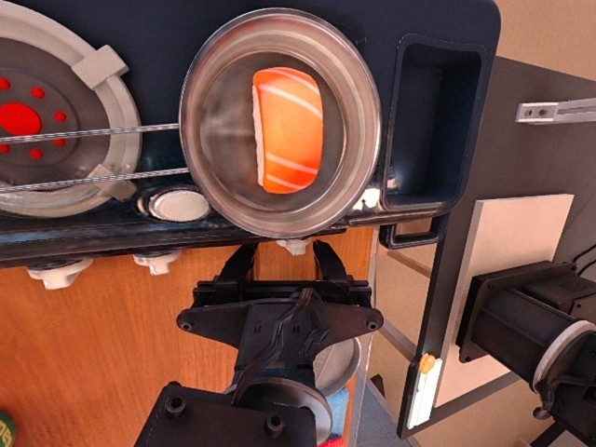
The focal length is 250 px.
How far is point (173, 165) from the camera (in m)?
0.131
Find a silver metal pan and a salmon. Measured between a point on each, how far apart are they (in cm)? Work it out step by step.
Silver metal pan: pixel (260, 38), depth ≈ 11.3 cm
Salmon: pixel (297, 105), depth ≈ 10.9 cm
Offset across the image ≈ 3.6 cm
Depth offset = 11.3 − 10.9 = 0.4 cm
Distance = √(offset across the image² + depth offset²) = √(3.6² + 0.4²) = 3.6 cm
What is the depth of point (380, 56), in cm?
15.4
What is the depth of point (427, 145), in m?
0.227
